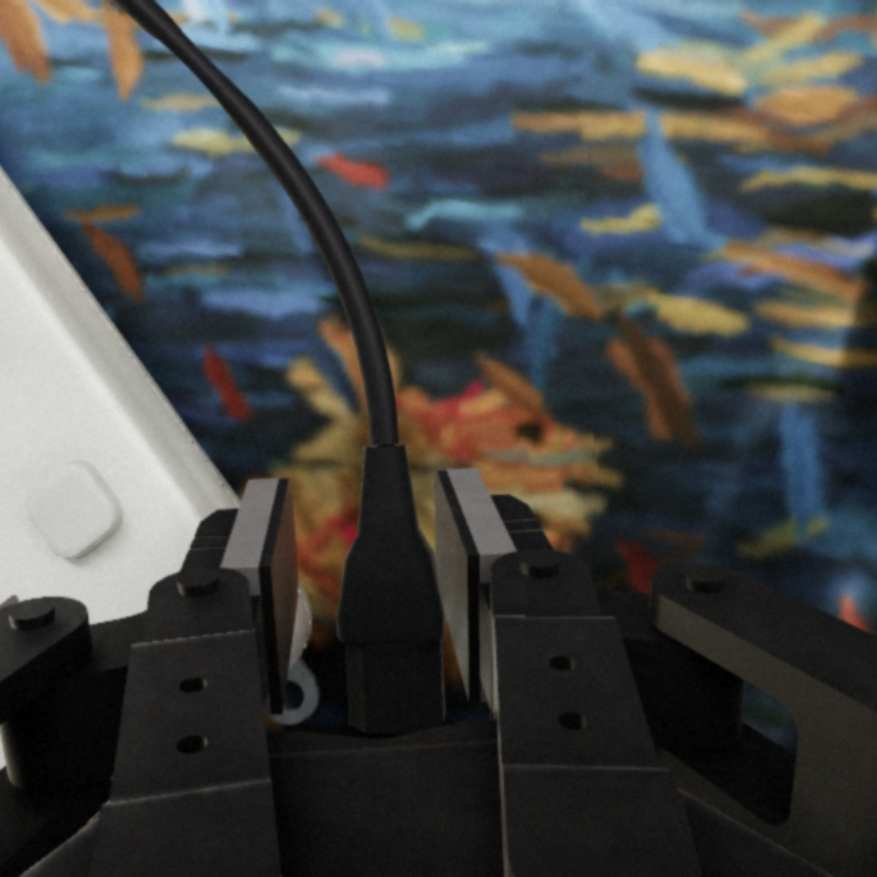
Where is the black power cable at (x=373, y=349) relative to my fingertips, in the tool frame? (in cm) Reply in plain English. In the tool frame, the offset from the fingertips to the black power cable at (x=373, y=349) is 0.3 centimetres to the right, 2.4 centimetres up and 4.0 centimetres forward.
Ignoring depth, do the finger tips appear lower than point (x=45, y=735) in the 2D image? No.
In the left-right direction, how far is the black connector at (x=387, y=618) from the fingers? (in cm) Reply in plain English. Roughly 0.5 centimetres to the right for the black connector at (x=387, y=618).
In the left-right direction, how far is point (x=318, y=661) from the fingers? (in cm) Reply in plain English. Roughly 0.9 centimetres to the left for point (x=318, y=661).
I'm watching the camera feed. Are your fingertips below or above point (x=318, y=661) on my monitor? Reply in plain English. The fingertips appear above point (x=318, y=661) in the 2D image.
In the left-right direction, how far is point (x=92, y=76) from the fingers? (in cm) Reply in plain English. Roughly 5.5 centimetres to the left for point (x=92, y=76).
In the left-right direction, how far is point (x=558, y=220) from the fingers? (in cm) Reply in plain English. Roughly 3.9 centimetres to the right for point (x=558, y=220).
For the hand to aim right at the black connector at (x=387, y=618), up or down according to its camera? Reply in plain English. Down from the camera's view.
